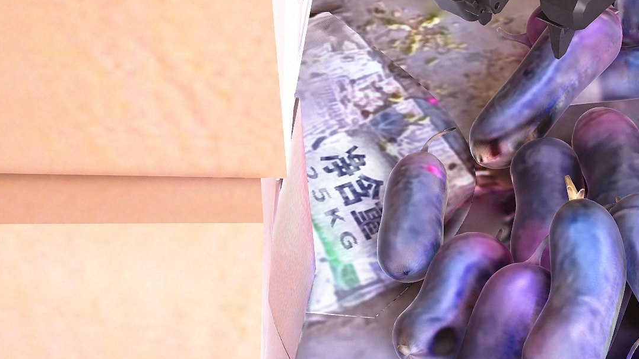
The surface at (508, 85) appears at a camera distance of 1.50m.
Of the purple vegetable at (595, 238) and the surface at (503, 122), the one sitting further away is the surface at (503, 122).
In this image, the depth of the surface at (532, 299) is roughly 1.28m.
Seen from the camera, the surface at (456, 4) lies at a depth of 1.34m.
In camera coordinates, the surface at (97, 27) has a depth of 0.87m.
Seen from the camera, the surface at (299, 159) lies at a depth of 1.31m.
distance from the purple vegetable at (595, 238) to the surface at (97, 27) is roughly 0.52m
